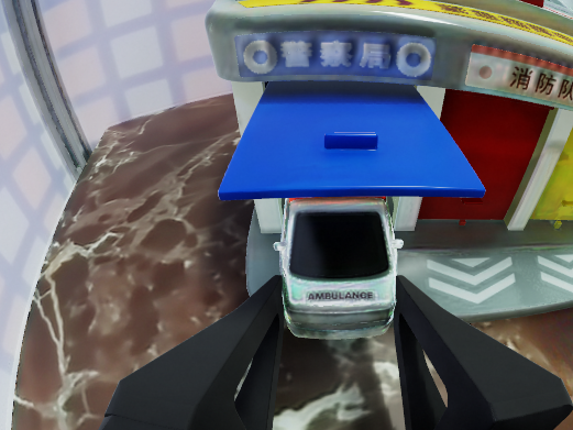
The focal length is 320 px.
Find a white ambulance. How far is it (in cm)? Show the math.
Location: (343, 258)
Edges: (280, 267), (397, 267)
Apparent span = 397 - 280 = 117 px
Actual span ~ 4.3 cm
Depth = focal length * actual span / apparent span = 320 * 4.3 / 117 = 11.8 cm
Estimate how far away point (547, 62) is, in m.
0.077
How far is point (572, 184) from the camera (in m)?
0.149
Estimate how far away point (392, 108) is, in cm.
8.8
